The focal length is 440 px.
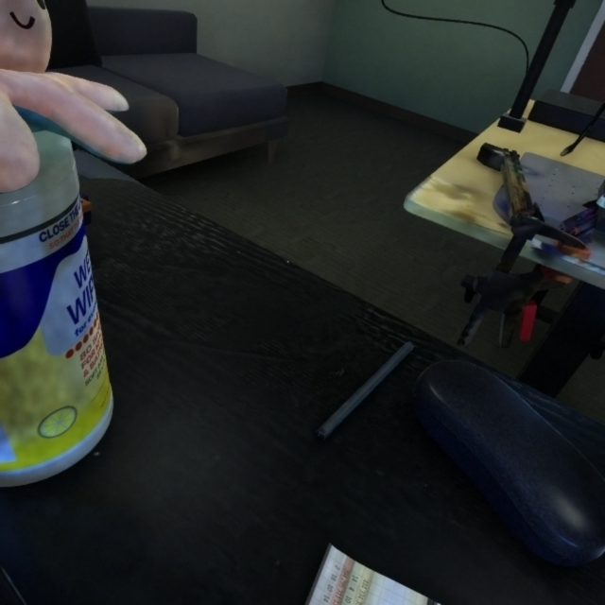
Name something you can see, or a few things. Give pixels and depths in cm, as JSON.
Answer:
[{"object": "thin grey rod", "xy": [370, 383], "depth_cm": 39.8}]

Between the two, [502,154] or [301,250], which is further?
[301,250]

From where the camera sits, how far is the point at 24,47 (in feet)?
0.610

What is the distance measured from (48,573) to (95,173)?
125.9cm

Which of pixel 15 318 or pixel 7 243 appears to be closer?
pixel 7 243

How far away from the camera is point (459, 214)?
677 mm

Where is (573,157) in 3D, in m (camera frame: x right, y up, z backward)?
(0.637, 0.341, -1.038)

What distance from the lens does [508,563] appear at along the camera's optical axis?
300 millimetres

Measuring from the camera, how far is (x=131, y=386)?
1.199 ft

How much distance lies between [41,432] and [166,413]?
0.098 m

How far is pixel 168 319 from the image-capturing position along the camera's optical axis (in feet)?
1.423

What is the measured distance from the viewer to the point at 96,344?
0.927 feet

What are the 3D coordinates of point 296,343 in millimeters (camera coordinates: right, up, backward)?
(-6, -41, -436)

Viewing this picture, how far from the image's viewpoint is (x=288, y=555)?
0.282m

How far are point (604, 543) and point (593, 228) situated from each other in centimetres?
53.4

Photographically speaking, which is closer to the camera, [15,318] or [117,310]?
[15,318]

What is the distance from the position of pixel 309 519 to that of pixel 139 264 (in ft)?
1.089

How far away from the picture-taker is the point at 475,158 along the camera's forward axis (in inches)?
35.85
